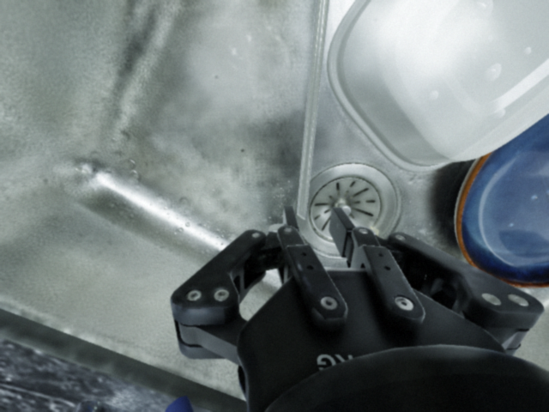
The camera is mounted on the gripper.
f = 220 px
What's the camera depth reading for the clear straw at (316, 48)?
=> 0.171 metres.
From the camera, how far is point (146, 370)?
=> 0.134 metres.
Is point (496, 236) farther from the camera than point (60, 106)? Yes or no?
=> Yes.
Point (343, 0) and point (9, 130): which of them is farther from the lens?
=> Point (343, 0).
